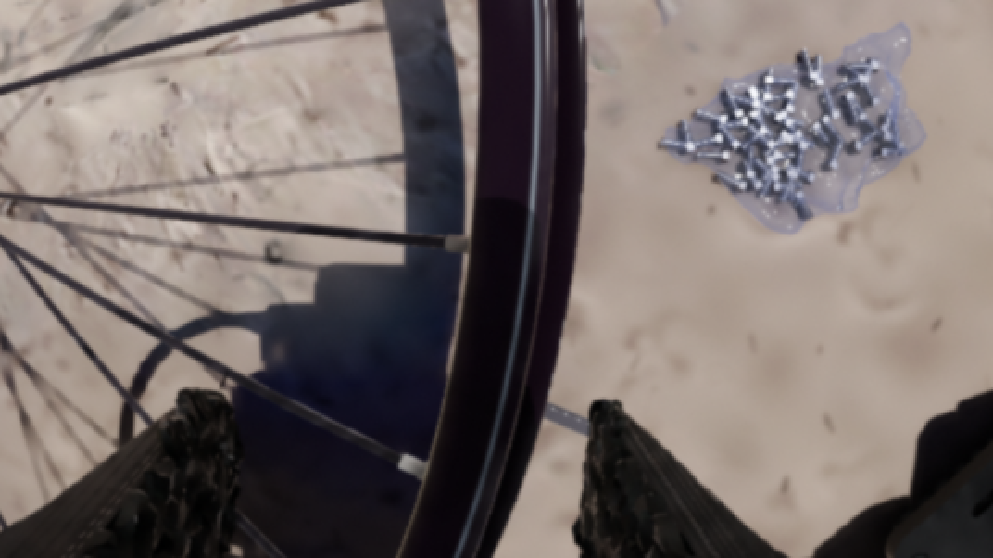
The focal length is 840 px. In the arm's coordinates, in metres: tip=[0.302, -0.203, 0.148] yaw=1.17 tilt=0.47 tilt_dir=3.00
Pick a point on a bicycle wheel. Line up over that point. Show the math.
Bicycle wheel: pixel (545, 54)
Where the gripper would land: (494, 258)
Offset right in the picture ≈ 0.014 m
Offset up in the picture ≈ 0.052 m
Picture right, in the arm's axes = (cos(yaw), sin(yaw)) = (cos(1.17), sin(1.17)) = (0.390, 0.921)
Picture up, in the arm's axes = (-sin(yaw), cos(yaw)) = (-0.921, 0.390)
Move = offset right * picture right + offset up * picture up = 0.014 * (0.390, 0.921) + 0.052 * (-0.921, 0.390) = (-0.042, 0.033) m
New position = tip + move = (0.302, -0.203) + (-0.042, 0.033) = (0.260, -0.170) m
Length of the move = sqrt((-0.042)^2 + 0.033^2) = 0.053 m
Lined up to begin with (within 0.02 m)? 0.053 >= 0.02, so no
